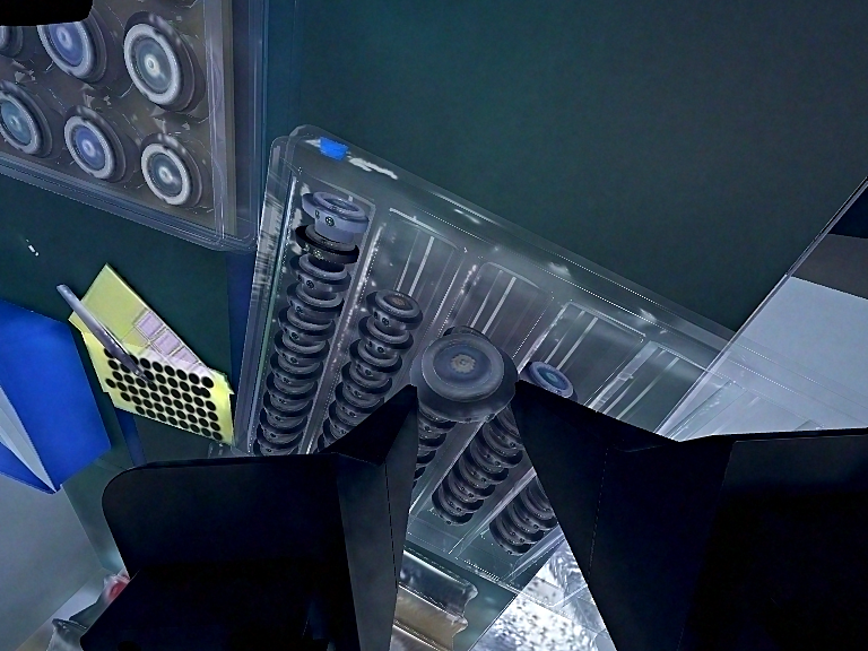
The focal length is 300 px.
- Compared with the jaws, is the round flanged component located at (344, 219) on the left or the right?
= left
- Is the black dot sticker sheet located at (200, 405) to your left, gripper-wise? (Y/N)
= Y.
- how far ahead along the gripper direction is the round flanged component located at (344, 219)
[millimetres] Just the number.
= 73
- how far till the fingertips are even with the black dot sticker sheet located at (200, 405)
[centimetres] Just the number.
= 18.3
